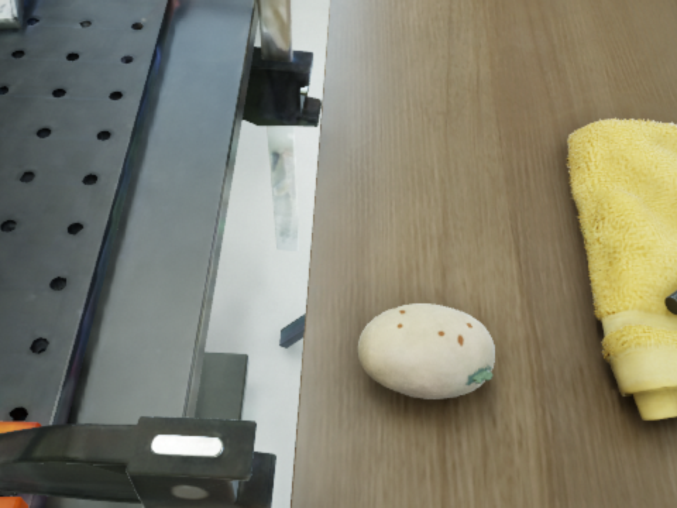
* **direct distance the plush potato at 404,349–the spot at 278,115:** 8 inches.
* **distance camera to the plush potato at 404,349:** 11 inches.
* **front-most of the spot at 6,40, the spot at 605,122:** The spot at 6,40.
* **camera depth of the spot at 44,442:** 7 inches.
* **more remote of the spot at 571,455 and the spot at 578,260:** The spot at 578,260.
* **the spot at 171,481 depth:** 7 inches.
